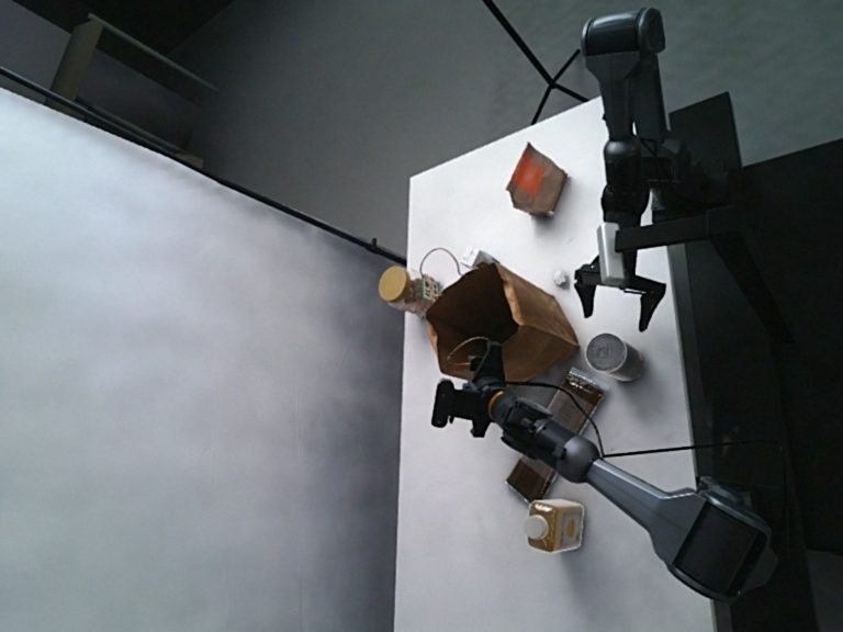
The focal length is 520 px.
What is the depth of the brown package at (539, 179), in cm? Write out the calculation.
Physical size ≈ 13.2 cm
Edge pixels: (524, 212), (549, 159)
Apparent size = √((549 - 524)² + (212 - 159)²) = 59 px
Depth = focal length × physical size / apparent size = 520 × 13.2 / 59 = 116.3 cm
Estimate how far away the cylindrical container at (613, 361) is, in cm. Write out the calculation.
Physical size ≈ 6.8 cm
Edge pixels: (606, 373), (623, 340)
Apparent size = √((623 - 606)² + (373 - 340)²) = 37 px
Depth = focal length × physical size / apparent size = 520 × 6.8 / 37 = 95.6 cm
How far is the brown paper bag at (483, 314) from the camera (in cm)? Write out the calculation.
Physical size ≈ 30.7 cm
Edge pixels: (426, 313), (566, 317)
Apparent size = √((566 - 426)² + (317 - 313)²) = 140 px
Depth = focal length × physical size / apparent size = 520 × 30.7 / 140 = 114.0 cm
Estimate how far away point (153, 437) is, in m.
1.156
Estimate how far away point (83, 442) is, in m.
1.049
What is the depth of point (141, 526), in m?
1.095
